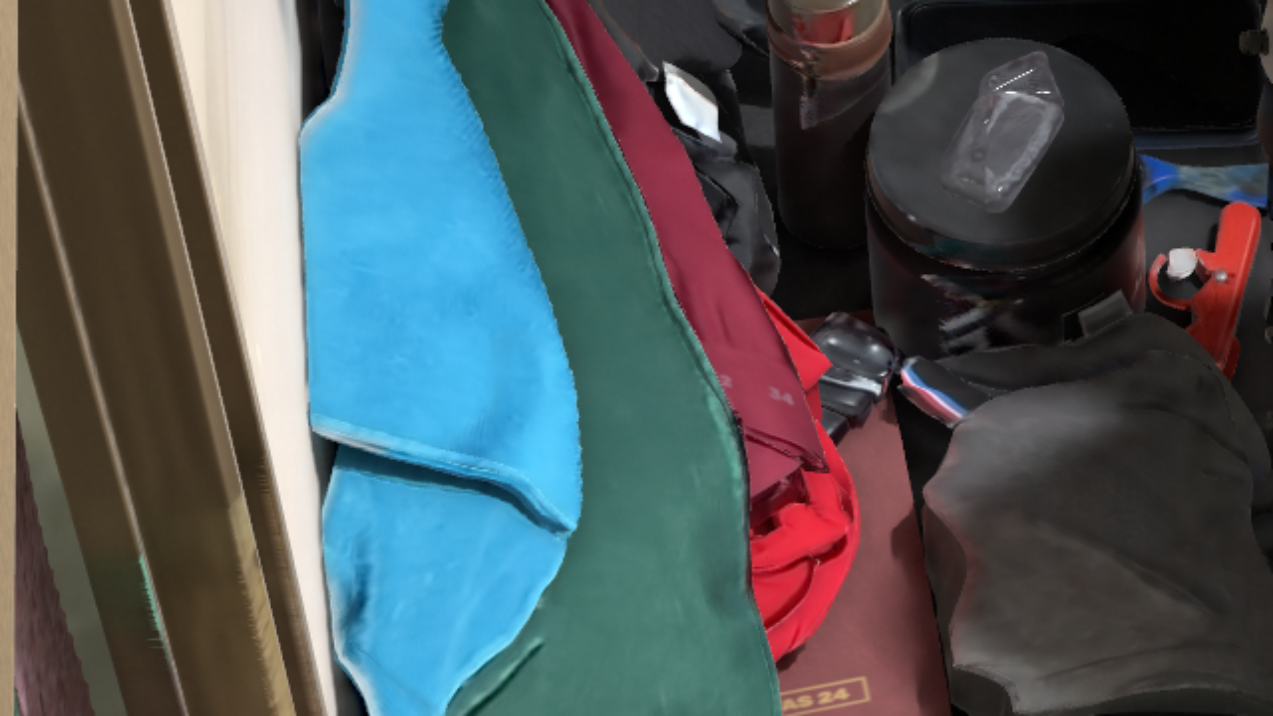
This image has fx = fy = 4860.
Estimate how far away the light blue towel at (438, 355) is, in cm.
213.5
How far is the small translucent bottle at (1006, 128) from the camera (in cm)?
207.5
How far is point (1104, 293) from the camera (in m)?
2.13
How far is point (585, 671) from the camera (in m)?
1.99
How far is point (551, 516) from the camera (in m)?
1.99
